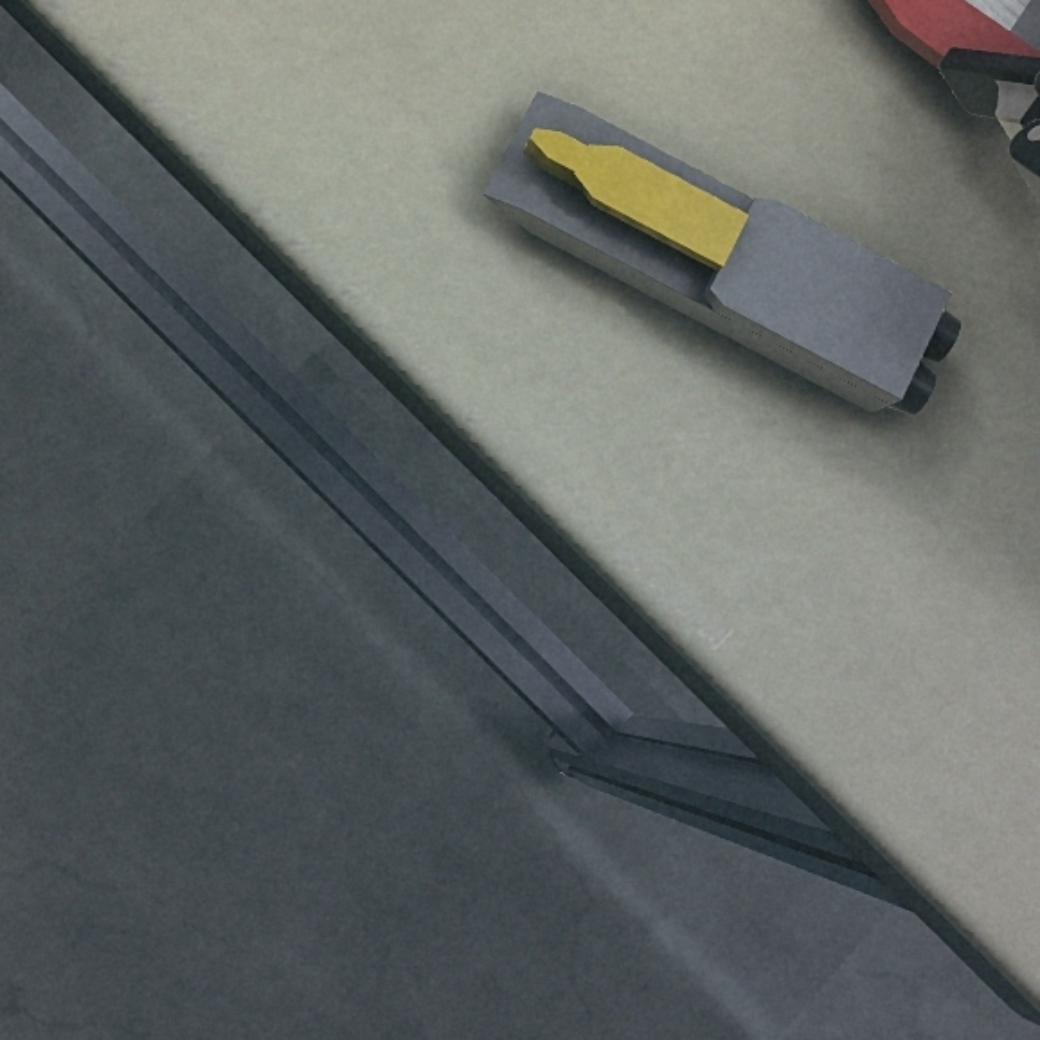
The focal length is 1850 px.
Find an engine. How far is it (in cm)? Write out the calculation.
Pixel: (862, 333)
Edges: (511, 141), (921, 358)
Size in the image = √((921 − 511)² + (358 − 141)²) = 464 px
Real size ≈ 12.3 cm
Depth = focal length × real size / size in the image = 1850 × 12.3 / 464 = 49.0 cm
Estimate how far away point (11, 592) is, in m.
1.35
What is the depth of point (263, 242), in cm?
50.5
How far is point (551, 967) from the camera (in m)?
1.35
